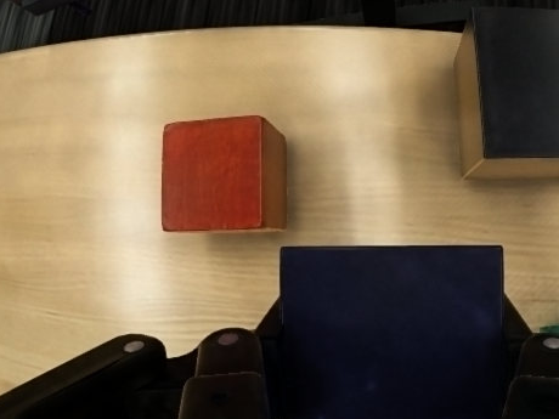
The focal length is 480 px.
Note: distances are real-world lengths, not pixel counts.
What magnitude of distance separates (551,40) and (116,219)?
0.251m

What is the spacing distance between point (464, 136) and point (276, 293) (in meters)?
0.127

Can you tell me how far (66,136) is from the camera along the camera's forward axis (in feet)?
0.977

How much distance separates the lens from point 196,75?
0.905 ft

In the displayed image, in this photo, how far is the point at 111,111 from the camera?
29.0 cm

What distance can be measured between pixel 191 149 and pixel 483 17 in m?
0.139

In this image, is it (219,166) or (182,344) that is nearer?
(219,166)

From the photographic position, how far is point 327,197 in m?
0.252

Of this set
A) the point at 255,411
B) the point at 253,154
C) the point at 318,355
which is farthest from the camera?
the point at 253,154

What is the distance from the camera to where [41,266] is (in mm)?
298

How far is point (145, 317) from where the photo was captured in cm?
27.5

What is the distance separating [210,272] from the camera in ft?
0.872

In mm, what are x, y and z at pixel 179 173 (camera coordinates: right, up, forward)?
(-47, 17, 220)

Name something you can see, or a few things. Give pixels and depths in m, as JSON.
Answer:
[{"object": "orange block", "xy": [247, 196], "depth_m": 0.210}, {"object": "black block", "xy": [534, 63], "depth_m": 0.165}]

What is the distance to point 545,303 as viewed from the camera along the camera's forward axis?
0.219 m

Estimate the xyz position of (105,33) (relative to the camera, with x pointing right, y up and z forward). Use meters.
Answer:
(-0.610, 0.578, 1.486)

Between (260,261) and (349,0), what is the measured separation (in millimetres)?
1211

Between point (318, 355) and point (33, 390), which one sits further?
point (318, 355)
